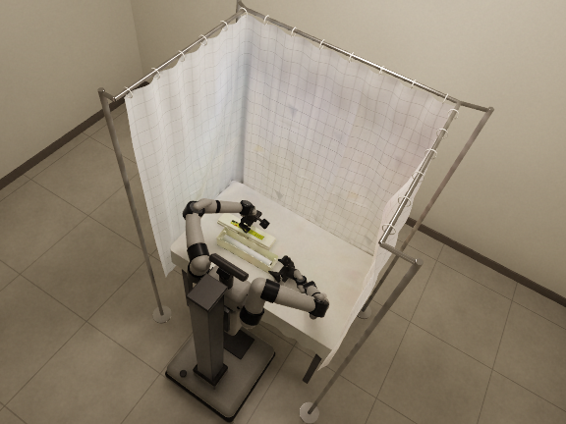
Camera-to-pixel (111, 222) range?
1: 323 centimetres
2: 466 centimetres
1
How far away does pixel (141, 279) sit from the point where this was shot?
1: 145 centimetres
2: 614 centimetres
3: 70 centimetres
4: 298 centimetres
4
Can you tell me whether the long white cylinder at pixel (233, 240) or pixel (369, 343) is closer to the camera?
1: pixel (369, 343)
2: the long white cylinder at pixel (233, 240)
2
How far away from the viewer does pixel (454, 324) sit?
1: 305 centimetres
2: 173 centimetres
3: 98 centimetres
1
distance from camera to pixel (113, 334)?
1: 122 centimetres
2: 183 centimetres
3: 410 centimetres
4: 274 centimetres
4
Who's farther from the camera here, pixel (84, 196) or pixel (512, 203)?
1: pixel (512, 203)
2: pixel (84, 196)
2
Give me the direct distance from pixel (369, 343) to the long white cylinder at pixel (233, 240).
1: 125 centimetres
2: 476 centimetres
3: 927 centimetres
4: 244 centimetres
1
